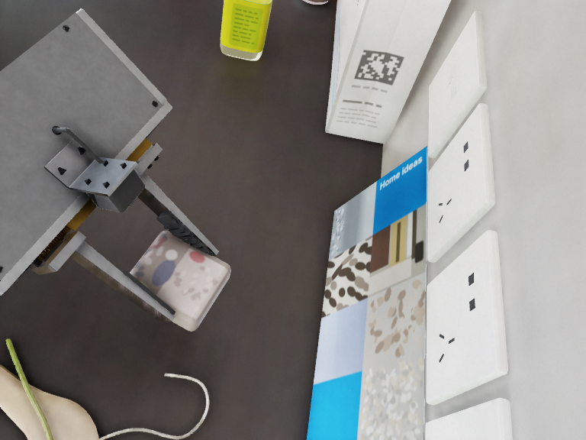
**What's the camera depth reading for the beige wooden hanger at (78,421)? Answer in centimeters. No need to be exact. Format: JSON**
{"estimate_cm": 40}

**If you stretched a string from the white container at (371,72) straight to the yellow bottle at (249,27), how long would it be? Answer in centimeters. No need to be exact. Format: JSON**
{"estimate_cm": 16}

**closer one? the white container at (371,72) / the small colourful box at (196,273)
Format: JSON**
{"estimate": "small colourful box"}

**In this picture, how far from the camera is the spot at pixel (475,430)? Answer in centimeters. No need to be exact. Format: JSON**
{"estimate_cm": 26}

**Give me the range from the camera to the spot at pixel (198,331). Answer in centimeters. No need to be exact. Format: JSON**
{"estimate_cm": 46}

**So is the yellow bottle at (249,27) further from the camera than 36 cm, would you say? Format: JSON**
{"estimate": true}

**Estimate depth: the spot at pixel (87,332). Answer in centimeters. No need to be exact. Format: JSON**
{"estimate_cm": 44}

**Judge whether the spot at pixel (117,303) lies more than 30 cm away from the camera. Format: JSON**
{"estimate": true}

